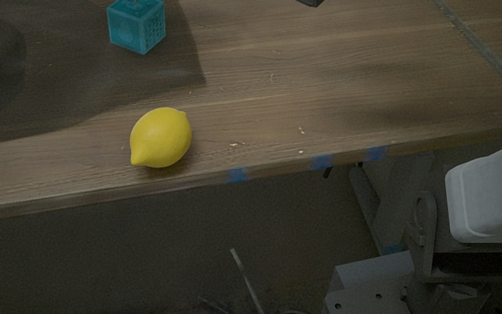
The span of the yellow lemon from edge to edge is 6.5 cm.
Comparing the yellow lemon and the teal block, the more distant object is the teal block.
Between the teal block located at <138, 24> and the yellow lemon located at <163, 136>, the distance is 21.1 cm.
